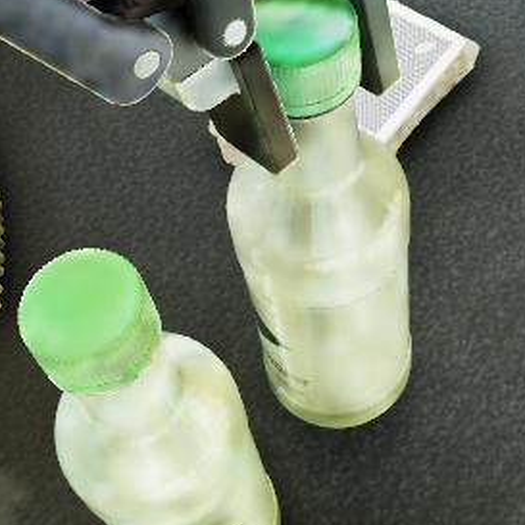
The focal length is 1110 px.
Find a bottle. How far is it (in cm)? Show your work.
Pixel: (327, 345)
Edges: (244, 276), (409, 233)
Apparent span = √((409 - 244)² + (276 - 233)²) = 171 px
Real span ≈ 4.4 cm
Depth = focal length × real span / apparent span = 1110 × 4.4 / 171 = 28.6 cm
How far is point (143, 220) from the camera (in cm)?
42.7
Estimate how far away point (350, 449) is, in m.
0.370
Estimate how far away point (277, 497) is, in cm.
36.3
